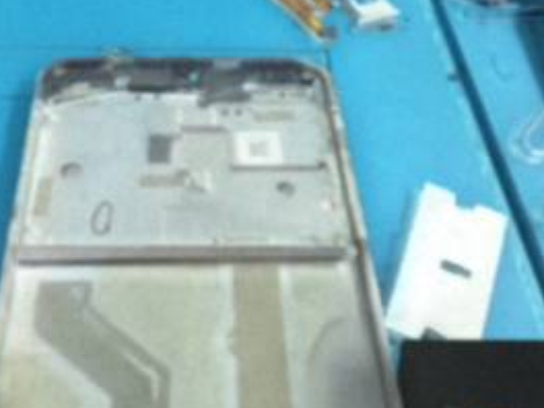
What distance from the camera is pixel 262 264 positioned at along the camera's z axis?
0.348 ft

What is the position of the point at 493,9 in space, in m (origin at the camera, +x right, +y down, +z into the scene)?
(0.064, -0.057, 0.175)

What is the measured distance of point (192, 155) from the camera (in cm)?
11.9

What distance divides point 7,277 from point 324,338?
64 mm

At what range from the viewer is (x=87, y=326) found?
0.09m

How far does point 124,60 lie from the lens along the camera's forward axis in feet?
0.43

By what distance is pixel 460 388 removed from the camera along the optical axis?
7.4cm

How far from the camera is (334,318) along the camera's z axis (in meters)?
0.10

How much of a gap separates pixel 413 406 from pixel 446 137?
0.08 m

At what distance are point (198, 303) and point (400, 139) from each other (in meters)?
0.07

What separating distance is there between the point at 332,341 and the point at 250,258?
2.3cm

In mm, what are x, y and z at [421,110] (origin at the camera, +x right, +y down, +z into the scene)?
(38, -24, 149)

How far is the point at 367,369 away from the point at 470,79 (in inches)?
3.66

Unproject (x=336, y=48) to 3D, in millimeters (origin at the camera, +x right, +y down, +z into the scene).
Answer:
(17, -44, 159)

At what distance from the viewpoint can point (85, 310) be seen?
0.09 metres

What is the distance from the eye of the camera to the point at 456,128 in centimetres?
14.7

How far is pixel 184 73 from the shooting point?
0.13 m
